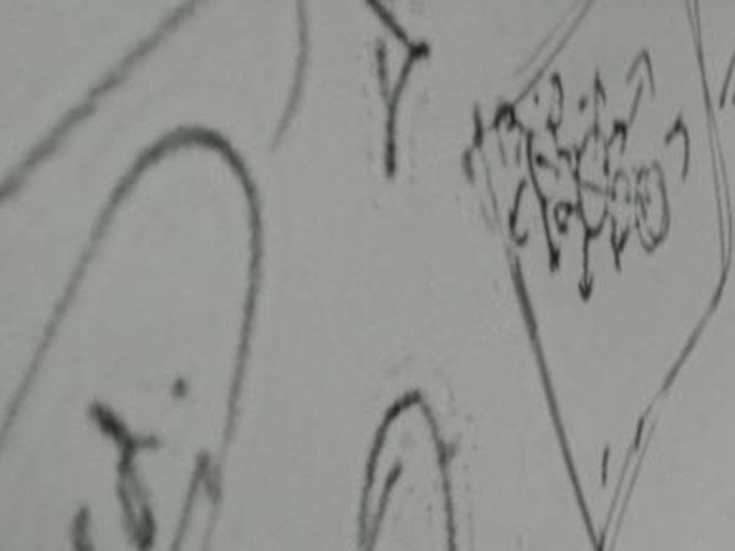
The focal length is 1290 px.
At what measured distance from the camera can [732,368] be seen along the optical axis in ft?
1.256

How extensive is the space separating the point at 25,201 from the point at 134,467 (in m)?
0.041

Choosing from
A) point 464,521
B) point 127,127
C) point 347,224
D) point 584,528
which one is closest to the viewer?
point 127,127

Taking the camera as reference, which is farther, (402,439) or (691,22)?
(691,22)

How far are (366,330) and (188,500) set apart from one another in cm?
5.1

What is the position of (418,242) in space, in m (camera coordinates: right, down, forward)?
(0.009, -0.006, 0.239)

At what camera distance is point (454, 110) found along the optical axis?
25.0cm

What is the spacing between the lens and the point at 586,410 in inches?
11.82

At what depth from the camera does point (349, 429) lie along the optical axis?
222mm

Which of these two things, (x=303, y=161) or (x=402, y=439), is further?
(x=402, y=439)

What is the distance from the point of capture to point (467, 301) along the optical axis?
25.5 cm

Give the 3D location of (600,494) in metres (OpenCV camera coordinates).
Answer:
(0.055, 0.052, 0.307)

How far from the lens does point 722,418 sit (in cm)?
37.6

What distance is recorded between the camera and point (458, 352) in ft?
0.826

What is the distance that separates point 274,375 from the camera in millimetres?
205

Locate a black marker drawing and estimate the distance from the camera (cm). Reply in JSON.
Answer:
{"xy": [515, 123], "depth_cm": 27.0}

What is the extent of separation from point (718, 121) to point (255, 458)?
21.9 centimetres

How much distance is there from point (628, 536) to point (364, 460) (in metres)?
0.120
